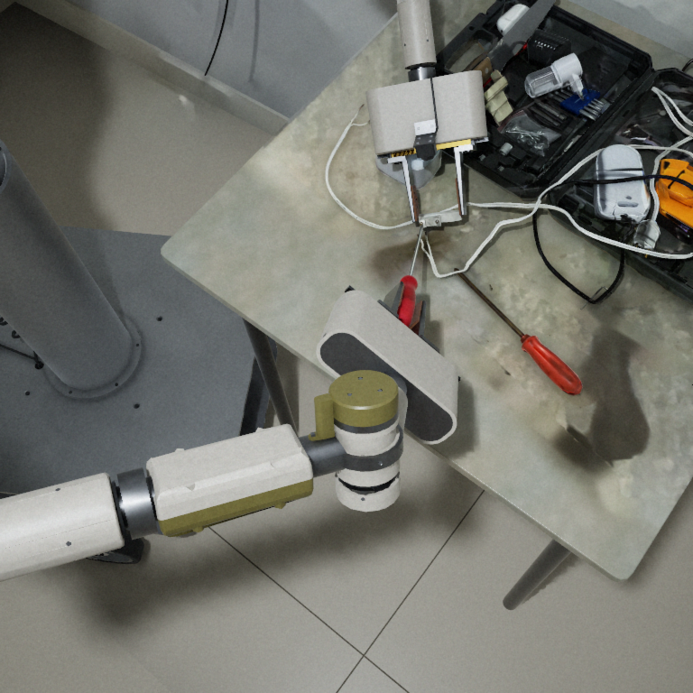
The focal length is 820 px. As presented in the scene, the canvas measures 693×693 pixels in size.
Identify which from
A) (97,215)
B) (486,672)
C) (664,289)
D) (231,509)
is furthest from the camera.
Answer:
(97,215)

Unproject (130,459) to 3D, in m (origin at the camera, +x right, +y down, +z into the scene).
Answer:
(-0.399, 0.209, 1.505)

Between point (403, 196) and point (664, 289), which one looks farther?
point (403, 196)

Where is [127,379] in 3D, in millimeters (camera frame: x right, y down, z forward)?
(-420, 63, 1563)

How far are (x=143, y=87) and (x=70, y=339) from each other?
4.136ft

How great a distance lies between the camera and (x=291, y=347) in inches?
42.10

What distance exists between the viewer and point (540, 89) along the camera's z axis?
1.18 m

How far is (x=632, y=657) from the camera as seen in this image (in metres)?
1.66

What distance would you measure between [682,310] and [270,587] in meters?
1.08

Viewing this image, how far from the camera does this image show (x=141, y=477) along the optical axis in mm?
559

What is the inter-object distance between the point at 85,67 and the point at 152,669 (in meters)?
1.72

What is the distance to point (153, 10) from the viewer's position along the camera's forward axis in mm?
2148

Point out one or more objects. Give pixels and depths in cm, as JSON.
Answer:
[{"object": "power plug", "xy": [646, 229], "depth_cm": 106.8}, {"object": "white cylinder", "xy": [562, 68], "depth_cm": 117.0}, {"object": "white cable", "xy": [536, 207], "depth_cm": 107.6}, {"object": "white rounded plastic block", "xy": [629, 207], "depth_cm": 107.6}, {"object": "beige plug adapter", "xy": [499, 106], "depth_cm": 117.0}, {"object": "kitchen knife", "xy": [505, 43], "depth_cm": 121.9}]

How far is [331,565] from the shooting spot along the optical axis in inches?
69.78

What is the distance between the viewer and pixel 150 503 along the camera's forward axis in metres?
0.55

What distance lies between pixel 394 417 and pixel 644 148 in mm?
751

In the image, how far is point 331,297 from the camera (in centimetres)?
109.8

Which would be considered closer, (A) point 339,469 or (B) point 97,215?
(A) point 339,469
